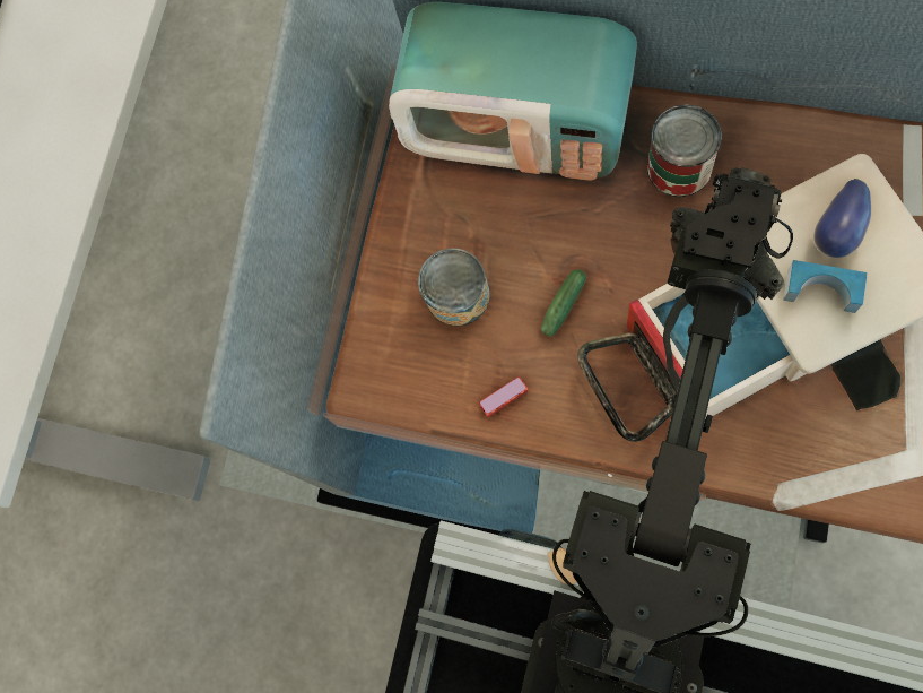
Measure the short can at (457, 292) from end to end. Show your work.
True size: about 8.0 cm
Edges: (437, 252), (472, 321)
Apparent size = sqrt((472 - 437)^2 + (321 - 252)^2) = 77 px
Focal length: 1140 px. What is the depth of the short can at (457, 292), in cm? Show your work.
Distance from the camera = focal length * true size / apparent size = 1140 * 8.0 / 77 = 118.4 cm
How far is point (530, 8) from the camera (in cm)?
109.1
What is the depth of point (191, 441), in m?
1.85
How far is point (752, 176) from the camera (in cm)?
83.0
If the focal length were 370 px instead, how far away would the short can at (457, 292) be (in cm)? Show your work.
Distance from the camera = focal length * true size / apparent size = 370 * 8.0 / 77 = 38.4 cm
